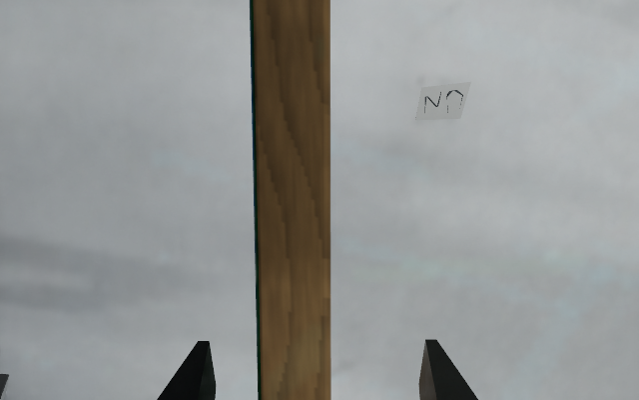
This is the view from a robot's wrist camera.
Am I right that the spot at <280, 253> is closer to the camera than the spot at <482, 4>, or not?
yes
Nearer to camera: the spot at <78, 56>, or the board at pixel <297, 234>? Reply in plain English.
Closer: the board at pixel <297, 234>
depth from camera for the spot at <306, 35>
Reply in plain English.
Its depth is about 2.8in.
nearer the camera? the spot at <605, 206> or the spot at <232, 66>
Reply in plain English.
Closer: the spot at <232, 66>
